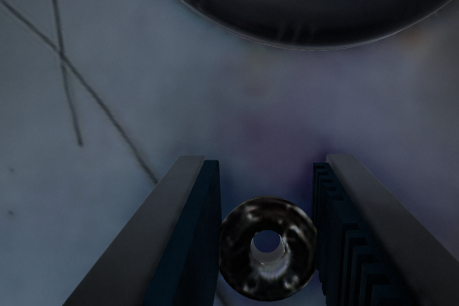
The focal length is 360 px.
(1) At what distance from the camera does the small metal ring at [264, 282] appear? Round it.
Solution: 8 centimetres
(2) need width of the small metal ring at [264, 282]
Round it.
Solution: 2 centimetres
